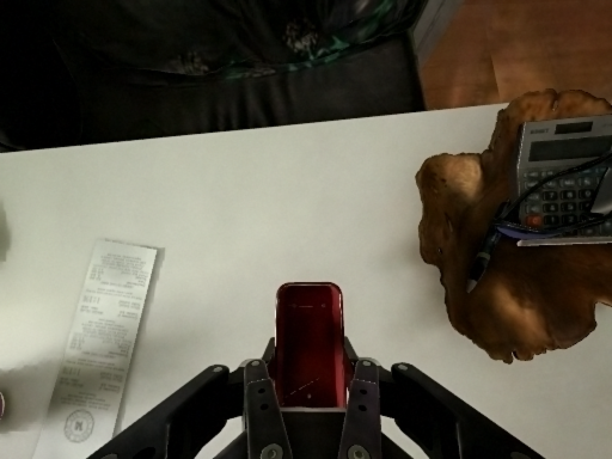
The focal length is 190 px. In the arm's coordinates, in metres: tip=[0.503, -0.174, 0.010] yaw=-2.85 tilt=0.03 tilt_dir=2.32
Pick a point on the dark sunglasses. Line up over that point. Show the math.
Dark sunglasses: pixel (599, 203)
Spot straight below the gripper: (307, 316)
Offset right in the image ≈ 0.315 m
Offset up in the image ≈ 0.128 m
Image right, in the arm's axes = (cos(yaw), sin(yaw)) = (cos(-2.85), sin(-2.85)) = (-0.958, -0.287)
Image up, in the arm's axes = (-sin(yaw), cos(yaw)) = (0.287, -0.958)
Move = offset right · image right + offset up · image up = 0.315 · (-0.958, -0.287) + 0.128 · (0.287, -0.958) = (-0.265, -0.213) m
New position = tip + move = (0.503, -0.174) + (-0.265, -0.213) = (0.238, -0.387) m
Distance to move = √((-0.265)² + (-0.213)²) = 0.340 m
Already lined up (within 0.02 m)? 0.340 ≥ 0.02, so no
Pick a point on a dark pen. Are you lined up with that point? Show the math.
Dark pen: pixel (477, 264)
Spot straight below the gripper: (307, 316)
Offset right in the image ≈ 0.189 m
Offset up in the image ≈ 0.062 m
Image right, in the arm's axes = (cos(yaw), sin(yaw)) = (cos(-2.85), sin(-2.85)) = (-0.958, -0.287)
Image up, in the arm's axes = (-sin(yaw), cos(yaw)) = (0.287, -0.958)
Move = offset right · image right + offset up · image up = 0.189 · (-0.958, -0.287) + 0.062 · (0.287, -0.958) = (-0.163, -0.114) m
New position = tip + move = (0.503, -0.174) + (-0.163, -0.114) = (0.340, -0.288) m
Distance to move = √((-0.163)² + (-0.114)²) = 0.199 m
Lined up (within 0.02 m)? 0.199 ≥ 0.02, so no
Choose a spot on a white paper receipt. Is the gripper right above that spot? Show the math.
White paper receipt: pixel (93, 385)
Spot straight below the gripper: (307, 316)
Offset right in the image ≈ -0.244 m
Offset up in the image ≈ -0.073 m
Image right, in the arm's axes = (cos(yaw), sin(yaw)) = (cos(-2.85), sin(-2.85)) = (-0.958, -0.287)
Image up, in the arm's axes = (-sin(yaw), cos(yaw)) = (0.287, -0.958)
Move = offset right · image right + offset up · image up = -0.244 · (-0.958, -0.287) + (-0.073) · (0.287, -0.958) = (0.213, 0.140) m
New position = tip + move = (0.503, -0.174) + (0.213, 0.140) = (0.716, -0.034) m
Distance to move = √(0.213² + 0.140²) = 0.255 m
Lined up (within 0.02 m)? 0.255 ≥ 0.02, so no
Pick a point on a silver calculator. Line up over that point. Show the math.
Silver calculator: pixel (543, 151)
Spot straight below the gripper: (307, 316)
Offset right in the image ≈ 0.269 m
Offset up in the image ≈ 0.191 m
Image right, in the arm's axes = (cos(yaw), sin(yaw)) = (cos(-2.85), sin(-2.85)) = (-0.958, -0.287)
Image up, in the arm's axes = (-sin(yaw), cos(yaw)) = (0.287, -0.958)
Move = offset right · image right + offset up · image up = 0.269 · (-0.958, -0.287) + 0.191 · (0.287, -0.958) = (-0.203, -0.260) m
New position = tip + move = (0.503, -0.174) + (-0.203, -0.260) = (0.300, -0.434) m
Distance to move = √((-0.203)² + (-0.260)²) = 0.330 m
Already lined up (within 0.02 m)? 0.330 ≥ 0.02, so no
